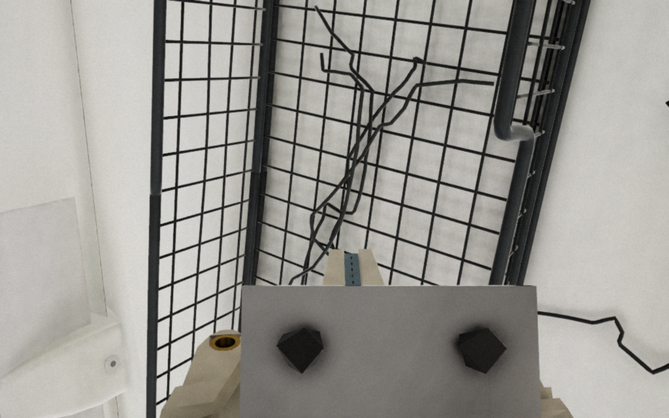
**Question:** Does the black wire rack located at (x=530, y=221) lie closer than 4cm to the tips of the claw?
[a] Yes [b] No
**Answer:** b

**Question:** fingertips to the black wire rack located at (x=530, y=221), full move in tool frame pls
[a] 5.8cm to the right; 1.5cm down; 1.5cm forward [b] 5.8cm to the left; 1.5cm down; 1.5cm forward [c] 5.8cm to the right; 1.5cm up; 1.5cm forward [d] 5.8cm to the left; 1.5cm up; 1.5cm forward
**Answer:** c

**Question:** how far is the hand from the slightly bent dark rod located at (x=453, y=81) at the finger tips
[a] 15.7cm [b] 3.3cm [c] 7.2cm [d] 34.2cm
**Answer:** c

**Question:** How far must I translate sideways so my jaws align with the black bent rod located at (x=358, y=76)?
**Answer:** 0.4cm to the right.

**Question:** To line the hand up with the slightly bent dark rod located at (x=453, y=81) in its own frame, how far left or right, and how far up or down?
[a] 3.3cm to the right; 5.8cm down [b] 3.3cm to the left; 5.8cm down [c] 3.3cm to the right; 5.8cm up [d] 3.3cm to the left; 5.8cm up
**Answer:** c

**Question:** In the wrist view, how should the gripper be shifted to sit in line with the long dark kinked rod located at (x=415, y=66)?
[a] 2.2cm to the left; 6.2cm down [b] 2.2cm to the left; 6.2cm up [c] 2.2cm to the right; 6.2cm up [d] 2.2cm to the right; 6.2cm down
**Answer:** c

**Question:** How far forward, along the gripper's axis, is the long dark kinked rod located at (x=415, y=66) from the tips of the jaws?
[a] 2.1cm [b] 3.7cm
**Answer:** b

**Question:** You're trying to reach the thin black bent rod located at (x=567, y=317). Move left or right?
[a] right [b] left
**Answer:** a

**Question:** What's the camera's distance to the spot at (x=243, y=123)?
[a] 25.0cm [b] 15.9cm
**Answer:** a

